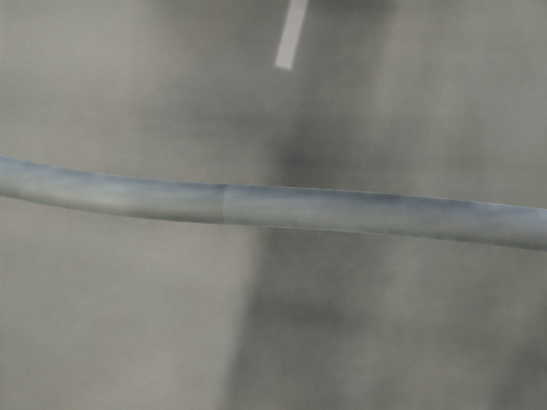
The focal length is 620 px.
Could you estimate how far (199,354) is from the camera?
0.160 meters

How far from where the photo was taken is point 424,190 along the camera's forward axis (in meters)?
0.163

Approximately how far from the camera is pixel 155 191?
107 millimetres

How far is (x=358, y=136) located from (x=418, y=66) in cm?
2.4

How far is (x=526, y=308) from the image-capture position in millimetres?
171

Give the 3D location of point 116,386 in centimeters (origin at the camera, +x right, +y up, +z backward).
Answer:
(-4.0, -4.7, -15.8)

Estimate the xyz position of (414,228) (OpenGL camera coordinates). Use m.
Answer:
(0.024, -0.004, -0.104)

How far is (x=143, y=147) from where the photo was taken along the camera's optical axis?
0.153 m

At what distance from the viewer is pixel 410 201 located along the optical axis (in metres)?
0.105

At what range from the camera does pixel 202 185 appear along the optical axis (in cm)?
10.8

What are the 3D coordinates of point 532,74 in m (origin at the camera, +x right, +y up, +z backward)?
(0.069, 0.035, -0.163)

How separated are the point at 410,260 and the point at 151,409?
0.258 ft

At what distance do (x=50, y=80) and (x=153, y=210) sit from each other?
61 millimetres

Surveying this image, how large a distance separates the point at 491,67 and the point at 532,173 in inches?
1.22

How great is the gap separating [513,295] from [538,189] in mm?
30

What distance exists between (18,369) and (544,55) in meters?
0.158

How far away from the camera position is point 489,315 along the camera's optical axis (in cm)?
16.9

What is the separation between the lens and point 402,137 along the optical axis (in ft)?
0.527
